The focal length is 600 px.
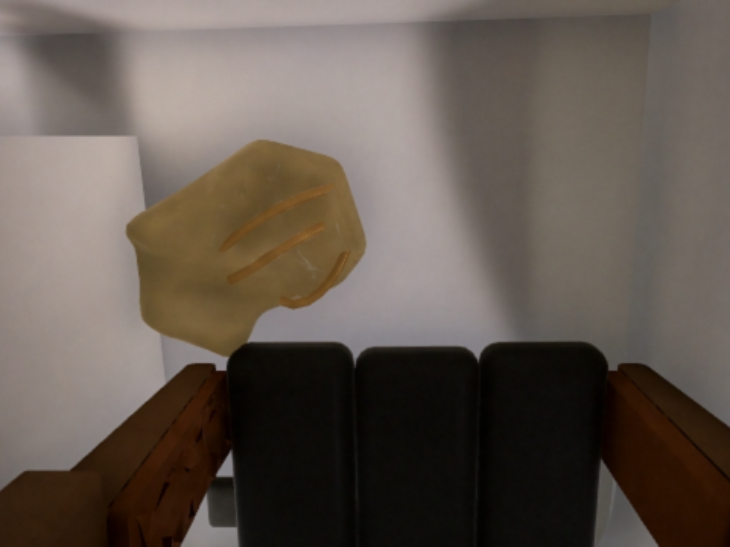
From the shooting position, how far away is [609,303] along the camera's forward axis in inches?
3.48

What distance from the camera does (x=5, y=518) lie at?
0.047 metres

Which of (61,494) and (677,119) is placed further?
(677,119)

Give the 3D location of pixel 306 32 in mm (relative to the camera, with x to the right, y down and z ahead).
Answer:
(-8, -33, 82)

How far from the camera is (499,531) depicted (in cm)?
8.6

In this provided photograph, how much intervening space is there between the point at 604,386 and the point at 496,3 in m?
0.052

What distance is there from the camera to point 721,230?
0.070m

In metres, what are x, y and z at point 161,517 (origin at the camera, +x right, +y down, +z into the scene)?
(-0.021, 0.025, 0.062)

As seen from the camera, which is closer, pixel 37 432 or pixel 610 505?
pixel 37 432

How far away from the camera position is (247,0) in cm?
6.6

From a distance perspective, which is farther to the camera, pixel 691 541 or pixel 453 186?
pixel 453 186

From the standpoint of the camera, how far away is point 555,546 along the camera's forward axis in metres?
0.086

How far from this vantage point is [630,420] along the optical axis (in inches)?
2.91

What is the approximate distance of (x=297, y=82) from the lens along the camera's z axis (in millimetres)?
83

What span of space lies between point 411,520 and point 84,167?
6.4 centimetres

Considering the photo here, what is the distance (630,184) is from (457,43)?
0.105 ft

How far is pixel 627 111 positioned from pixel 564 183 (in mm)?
13
